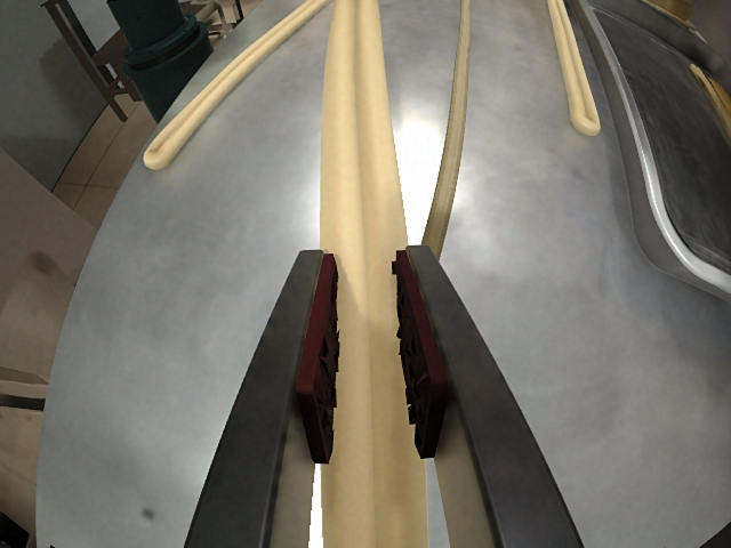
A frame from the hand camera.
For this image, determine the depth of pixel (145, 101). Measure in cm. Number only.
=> 43.8
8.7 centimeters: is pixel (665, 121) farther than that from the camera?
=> yes
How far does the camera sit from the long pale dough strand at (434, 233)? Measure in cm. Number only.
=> 15.7
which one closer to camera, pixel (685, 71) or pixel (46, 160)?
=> pixel (685, 71)
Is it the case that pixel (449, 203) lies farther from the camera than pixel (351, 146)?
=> yes
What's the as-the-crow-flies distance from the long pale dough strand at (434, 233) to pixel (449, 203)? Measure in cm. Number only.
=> 2.0
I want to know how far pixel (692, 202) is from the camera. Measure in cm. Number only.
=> 17.5
